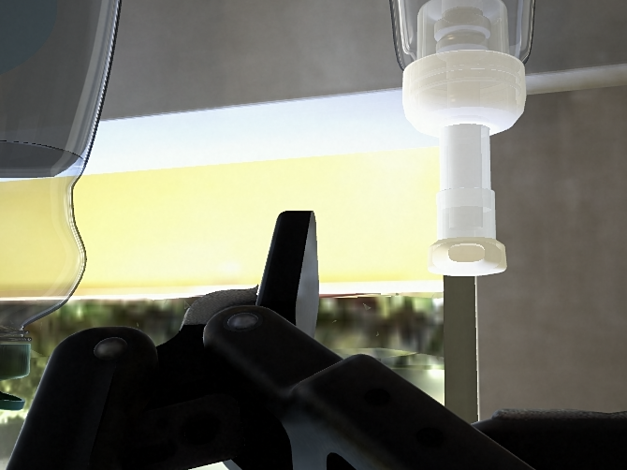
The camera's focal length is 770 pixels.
- Left or right: which way must the jaws travel to line up with pixel column 105, row 170?
Options: right | left
- left
- Pixel column 304, row 1 — how much sideways and how much up or down to line up?
Options: 61 mm to the right, then 9 mm up | 61 mm to the left, then 9 mm up
- 61 mm to the left, then 9 mm up
- Could you estimate how far pixel column 494, row 356 is from the fingertips of the gripper?
Options: 255 mm | 65 mm | 103 mm | 162 mm
- 162 mm
- Determine if the end effector, advanced 400 mm along its pointing direction, would still be short of pixel column 304, row 1.
Options: Yes | No
- No
